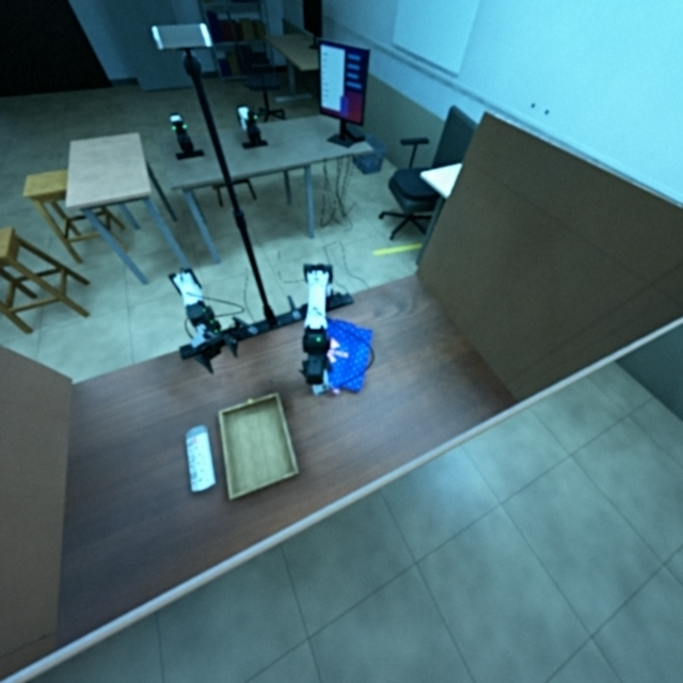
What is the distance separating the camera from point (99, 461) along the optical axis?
0.897 meters

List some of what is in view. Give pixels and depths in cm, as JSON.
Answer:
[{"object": "box", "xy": [253, 432], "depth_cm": 96.3}, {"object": "white power strip", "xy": [197, 482], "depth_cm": 85.3}]

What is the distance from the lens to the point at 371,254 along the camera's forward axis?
261.0cm

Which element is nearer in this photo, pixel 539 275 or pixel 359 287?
pixel 539 275

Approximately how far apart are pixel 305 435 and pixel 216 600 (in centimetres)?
105.2

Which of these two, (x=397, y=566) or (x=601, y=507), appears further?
(x=601, y=507)

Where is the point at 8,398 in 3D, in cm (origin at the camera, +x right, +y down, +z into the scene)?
(-98.6, 16.9, 77.8)

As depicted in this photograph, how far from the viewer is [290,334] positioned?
3.933 feet

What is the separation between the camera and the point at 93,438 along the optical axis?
935mm

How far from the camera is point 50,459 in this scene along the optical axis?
2.751ft

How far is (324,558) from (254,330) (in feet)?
4.027

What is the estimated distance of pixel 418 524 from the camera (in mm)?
1457

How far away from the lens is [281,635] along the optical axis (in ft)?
3.973

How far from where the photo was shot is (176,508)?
2.744ft

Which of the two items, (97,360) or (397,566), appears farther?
(97,360)

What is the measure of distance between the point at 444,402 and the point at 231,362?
0.897 m

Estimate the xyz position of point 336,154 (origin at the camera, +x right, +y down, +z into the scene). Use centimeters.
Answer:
(-3.9, -151.1, 212.4)

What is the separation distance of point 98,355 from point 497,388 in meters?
2.548
